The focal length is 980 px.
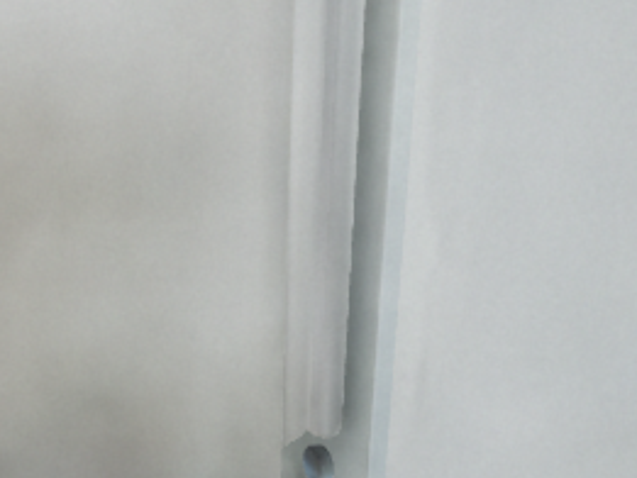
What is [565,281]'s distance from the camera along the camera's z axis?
0.669 ft

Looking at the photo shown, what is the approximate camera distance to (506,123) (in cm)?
18.6

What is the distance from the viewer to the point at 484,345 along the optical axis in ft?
0.654

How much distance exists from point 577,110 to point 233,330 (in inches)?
2.95

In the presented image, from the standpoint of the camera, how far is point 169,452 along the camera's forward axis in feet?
0.566

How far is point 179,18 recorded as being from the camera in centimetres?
15.2

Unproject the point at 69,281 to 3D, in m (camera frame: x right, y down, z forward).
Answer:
(-0.040, 0.007, 0.154)

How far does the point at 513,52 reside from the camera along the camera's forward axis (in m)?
0.183

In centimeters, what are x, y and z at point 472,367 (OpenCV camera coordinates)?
(2.9, 2.6, 20.0)

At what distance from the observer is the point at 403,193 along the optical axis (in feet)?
0.592

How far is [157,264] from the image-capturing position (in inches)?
6.35

